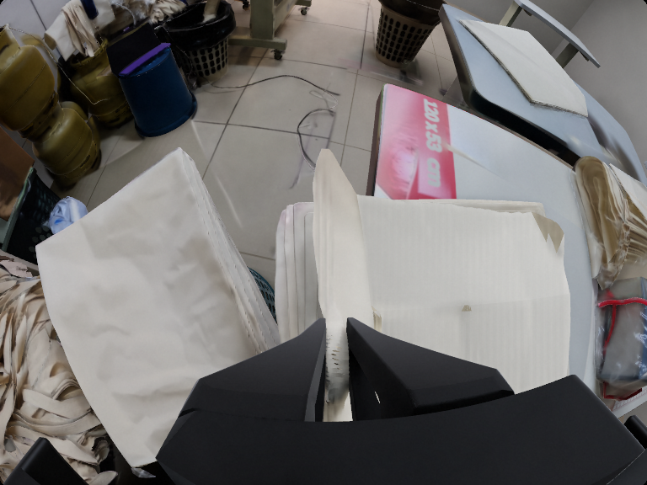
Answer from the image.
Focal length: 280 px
(1) The olive gas cylinder @ (x=70, y=150) is how far from the camera (centimetres)? Reply in plain English.
Solution: Depth: 85.5 cm.
(2) The cream fabric strip @ (x=74, y=407) closer than 10 cm to the lens?
Solution: no
(3) How much greater is the camera distance to pixel (x=136, y=99) than to pixel (x=628, y=195) (centimetres)? Reply in plain English.
Solution: Pixel (x=136, y=99) is 65.6 cm farther back.
